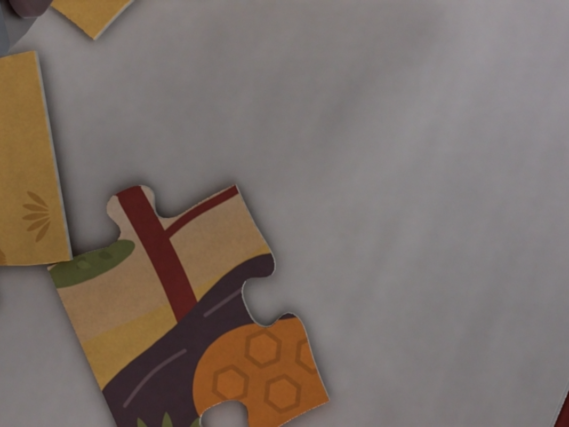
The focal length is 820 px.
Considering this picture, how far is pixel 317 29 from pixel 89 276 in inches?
3.24

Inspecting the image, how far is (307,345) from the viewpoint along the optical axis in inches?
7.82

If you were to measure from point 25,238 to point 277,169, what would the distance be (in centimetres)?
6.4

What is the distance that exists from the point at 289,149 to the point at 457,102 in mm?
42

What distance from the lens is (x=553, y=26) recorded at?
190mm

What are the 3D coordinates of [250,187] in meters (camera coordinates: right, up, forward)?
(-0.008, 0.006, 0.201)

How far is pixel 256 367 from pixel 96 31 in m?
0.090

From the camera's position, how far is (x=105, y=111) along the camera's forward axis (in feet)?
0.668

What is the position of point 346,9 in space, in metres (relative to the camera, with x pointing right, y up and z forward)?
(0.015, 0.049, 0.196)

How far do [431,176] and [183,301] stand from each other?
6.8 cm

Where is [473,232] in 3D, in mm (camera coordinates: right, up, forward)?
(45, -5, 195)

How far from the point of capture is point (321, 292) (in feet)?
0.657

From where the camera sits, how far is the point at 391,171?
0.645 feet

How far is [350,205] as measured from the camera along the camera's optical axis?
19.8 cm

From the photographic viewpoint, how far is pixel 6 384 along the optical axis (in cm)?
21.1

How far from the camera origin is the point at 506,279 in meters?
0.195

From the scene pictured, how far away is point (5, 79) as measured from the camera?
20.2 cm

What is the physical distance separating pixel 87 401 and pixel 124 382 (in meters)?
0.012
